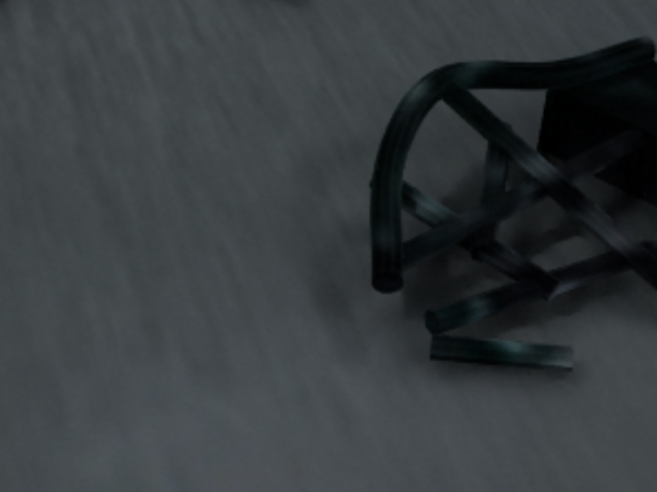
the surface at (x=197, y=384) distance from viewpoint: 232 mm
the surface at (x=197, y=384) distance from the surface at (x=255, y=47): 98 mm
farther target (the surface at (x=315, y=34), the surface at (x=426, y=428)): the surface at (x=315, y=34)
